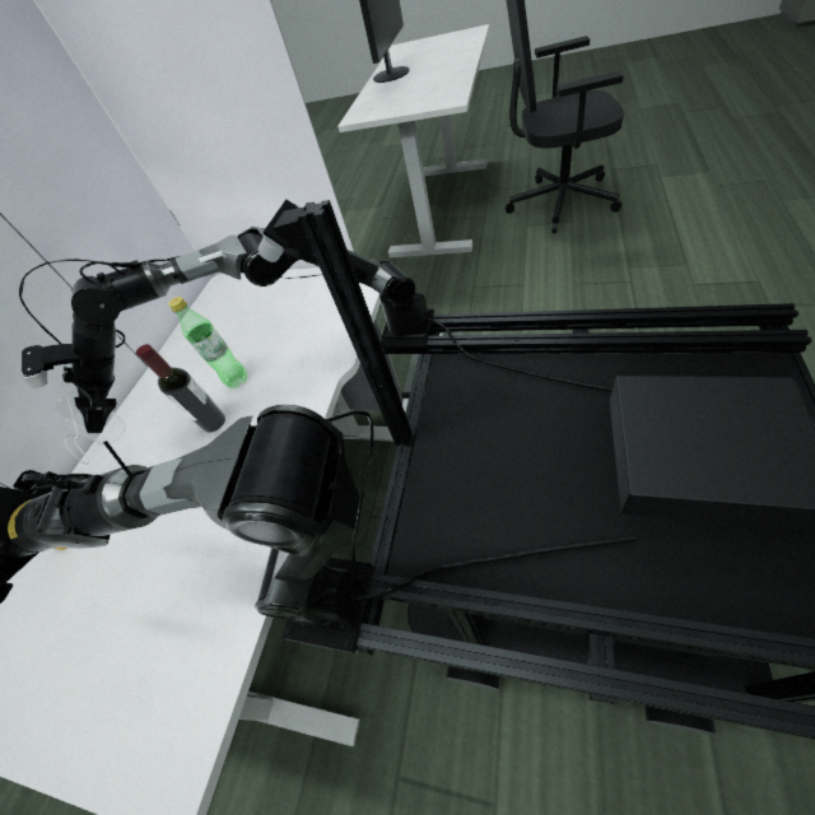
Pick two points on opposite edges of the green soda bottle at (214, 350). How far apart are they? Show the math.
Physical span ≈ 21.5 cm
Endpoints: (181, 310), (242, 383)
Span in pixels = √((242 − 181)² + (383 − 310)²) = 95 px
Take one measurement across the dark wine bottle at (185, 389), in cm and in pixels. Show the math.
Physical span ≈ 6.2 cm
Endpoints: (173, 402), (195, 380)
Span in pixels = √((195 − 173)² + (402 − 380)²) = 31 px
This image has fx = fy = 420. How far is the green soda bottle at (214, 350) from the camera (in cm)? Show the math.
Depth = focal length × physical span / span in pixels = 420 × 21.5 / 95 = 95.1 cm
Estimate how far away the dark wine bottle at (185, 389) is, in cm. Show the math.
Depth = focal length × physical span / span in pixels = 420 × 6.2 / 31 = 84.0 cm
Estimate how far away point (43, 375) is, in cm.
64.1
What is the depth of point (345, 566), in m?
0.67
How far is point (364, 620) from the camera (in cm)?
66.4
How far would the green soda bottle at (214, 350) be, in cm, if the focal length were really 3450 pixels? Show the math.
Depth = focal length × physical span / span in pixels = 3450 × 21.5 / 95 = 780.8 cm
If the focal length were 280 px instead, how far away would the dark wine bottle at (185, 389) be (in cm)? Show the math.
Depth = focal length × physical span / span in pixels = 280 × 6.2 / 31 = 56.0 cm
